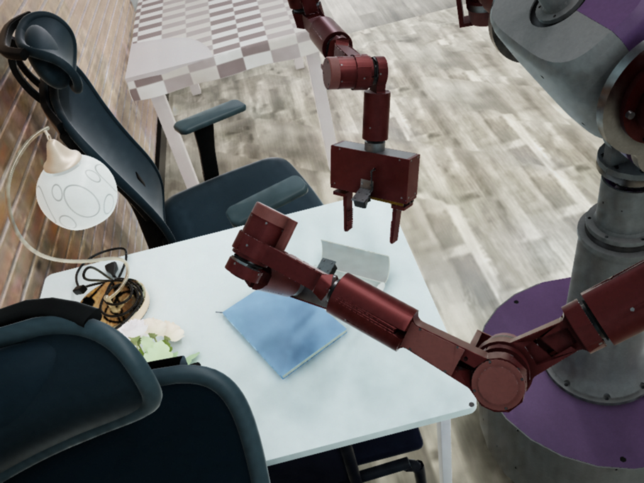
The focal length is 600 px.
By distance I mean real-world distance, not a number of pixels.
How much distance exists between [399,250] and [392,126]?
1.874 metres

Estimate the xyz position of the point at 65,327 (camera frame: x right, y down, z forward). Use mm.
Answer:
(-285, 96, 671)

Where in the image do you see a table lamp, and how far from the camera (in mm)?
[65, 198], 1042 mm

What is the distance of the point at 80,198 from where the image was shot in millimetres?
1047

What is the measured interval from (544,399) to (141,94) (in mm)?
1790

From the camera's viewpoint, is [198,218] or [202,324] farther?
[198,218]

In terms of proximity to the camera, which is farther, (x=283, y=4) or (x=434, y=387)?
(x=283, y=4)

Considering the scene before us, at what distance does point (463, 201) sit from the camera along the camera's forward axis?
247.5 cm

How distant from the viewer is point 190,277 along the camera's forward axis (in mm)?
1292

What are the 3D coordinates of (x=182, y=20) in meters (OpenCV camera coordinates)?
(-0.613, -0.969, 2.651)

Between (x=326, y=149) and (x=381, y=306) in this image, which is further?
(x=326, y=149)

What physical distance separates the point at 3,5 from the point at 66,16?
0.573 meters

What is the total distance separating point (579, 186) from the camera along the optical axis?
241.4 centimetres

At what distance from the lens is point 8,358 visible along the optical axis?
65.9 centimetres

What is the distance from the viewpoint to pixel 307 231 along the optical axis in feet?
4.384

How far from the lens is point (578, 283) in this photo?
125.5 centimetres

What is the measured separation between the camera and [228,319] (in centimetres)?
117.0

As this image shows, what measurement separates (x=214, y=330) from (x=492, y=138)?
6.542ft
